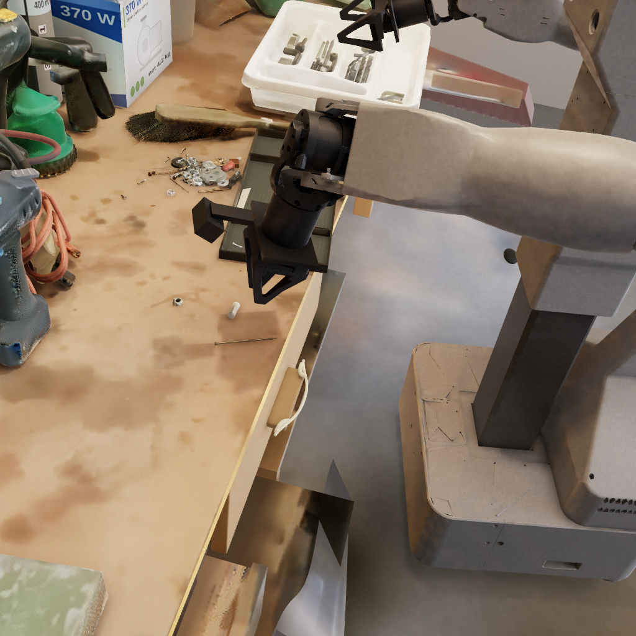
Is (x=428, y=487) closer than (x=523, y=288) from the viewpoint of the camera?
No

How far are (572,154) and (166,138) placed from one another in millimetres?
765

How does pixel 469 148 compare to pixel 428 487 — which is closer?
pixel 469 148

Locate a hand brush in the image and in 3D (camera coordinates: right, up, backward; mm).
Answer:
(161,125), at (-254, 314, -1228)

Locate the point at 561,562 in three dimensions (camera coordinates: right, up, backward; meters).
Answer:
(0.523, -0.524, -1.618)

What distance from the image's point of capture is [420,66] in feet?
4.70

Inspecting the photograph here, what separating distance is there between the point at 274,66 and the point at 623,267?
0.73 m

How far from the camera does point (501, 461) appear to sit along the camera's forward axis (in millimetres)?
1607

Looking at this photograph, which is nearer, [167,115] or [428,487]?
[167,115]

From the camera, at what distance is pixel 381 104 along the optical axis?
72.4 cm

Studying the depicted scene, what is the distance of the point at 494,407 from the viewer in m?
1.56

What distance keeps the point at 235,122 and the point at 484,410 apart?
2.633 ft

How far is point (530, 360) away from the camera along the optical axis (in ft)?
4.76

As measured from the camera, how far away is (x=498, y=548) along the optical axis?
156.0 centimetres

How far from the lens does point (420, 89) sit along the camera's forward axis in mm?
1363

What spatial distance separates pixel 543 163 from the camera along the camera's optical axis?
66.4 cm

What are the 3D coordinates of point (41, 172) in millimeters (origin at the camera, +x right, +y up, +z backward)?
(-412, 217, -1127)

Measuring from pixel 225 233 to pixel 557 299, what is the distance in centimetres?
60.9
